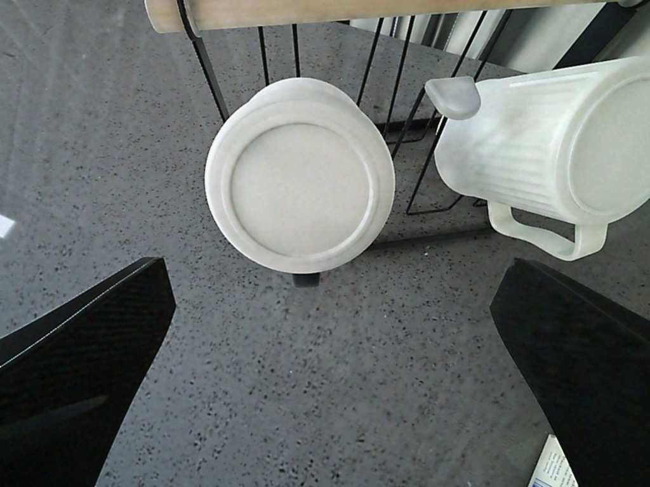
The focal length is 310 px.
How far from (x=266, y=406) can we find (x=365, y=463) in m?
0.08

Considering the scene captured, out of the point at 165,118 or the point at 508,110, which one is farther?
the point at 165,118

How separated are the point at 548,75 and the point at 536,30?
0.867ft

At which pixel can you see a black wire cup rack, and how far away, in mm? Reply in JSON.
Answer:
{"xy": [168, 12], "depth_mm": 126}

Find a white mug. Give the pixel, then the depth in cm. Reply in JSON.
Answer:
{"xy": [272, 201], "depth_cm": 13.9}

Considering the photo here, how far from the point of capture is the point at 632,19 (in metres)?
0.34

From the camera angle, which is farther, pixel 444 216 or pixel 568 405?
pixel 444 216

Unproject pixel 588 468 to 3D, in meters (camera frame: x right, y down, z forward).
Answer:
(0.054, 0.046, 0.063)

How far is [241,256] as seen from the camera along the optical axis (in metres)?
0.27

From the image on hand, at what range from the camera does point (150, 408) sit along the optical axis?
0.23 metres

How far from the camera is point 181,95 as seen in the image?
33.5 centimetres

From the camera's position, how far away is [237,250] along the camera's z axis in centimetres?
27.4

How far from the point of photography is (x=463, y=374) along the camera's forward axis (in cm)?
24.4

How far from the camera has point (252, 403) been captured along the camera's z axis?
23.1 centimetres

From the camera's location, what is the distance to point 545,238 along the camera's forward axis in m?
0.20

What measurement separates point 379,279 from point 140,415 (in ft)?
0.70

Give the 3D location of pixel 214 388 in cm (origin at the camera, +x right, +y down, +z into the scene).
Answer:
(-8.5, 11.1, 23.4)

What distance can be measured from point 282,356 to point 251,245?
132mm

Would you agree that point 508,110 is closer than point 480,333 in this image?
Yes
